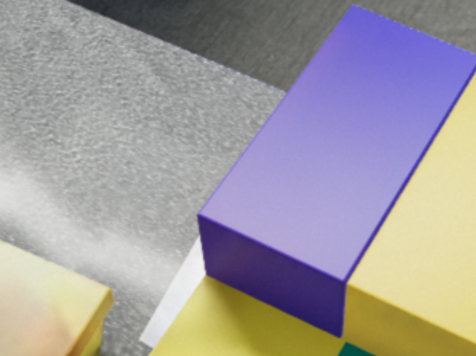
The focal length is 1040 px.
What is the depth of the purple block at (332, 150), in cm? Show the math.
True span ≈ 20.0 cm
Edges: (257, 298), (397, 23)
Span in pixels = √((397 - 257)² + (298 - 23)²) = 309 px
Depth = focal length · true span / span in pixels = 1040 · 20.0 / 309 = 67.3 cm
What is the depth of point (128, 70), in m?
0.81
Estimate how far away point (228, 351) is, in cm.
60.7
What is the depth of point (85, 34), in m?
0.82
